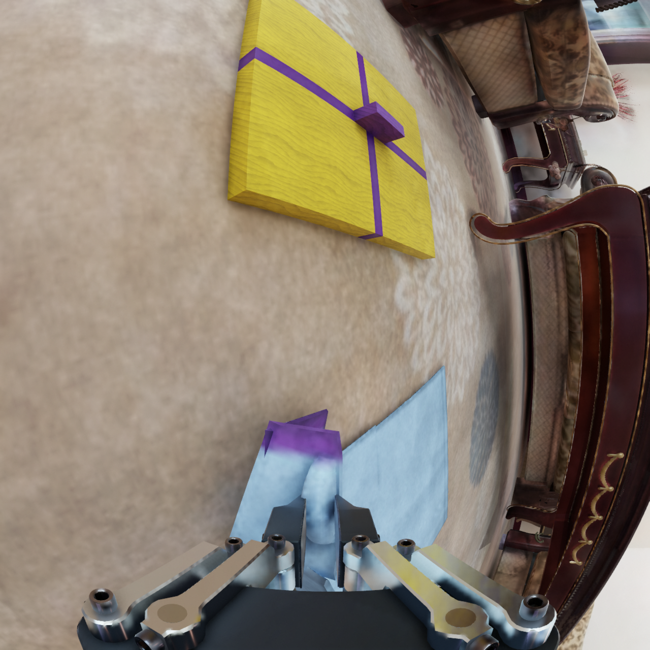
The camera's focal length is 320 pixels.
**Question:** Estimate how far from the lens the lid near column 349, row 117 is. In inches, please.
**Answer:** About 10.2 inches from the camera.

**Question:** Could you estimate how far the spot at pixel column 455, row 466 is from the camera? In inches, please.
**Answer:** It's roughly 21.7 inches from the lens.

**Question:** Would you say the spot at pixel column 262, row 349 sits under 10 inches away from the camera? Write 1 for yes and 0 for no.
**Answer:** 1

**Question:** How much distance lies between the spot at pixel column 303, row 398 and the lid near column 349, row 117, point to point? In inches, please.
**Answer:** Somewhere around 9.9 inches.

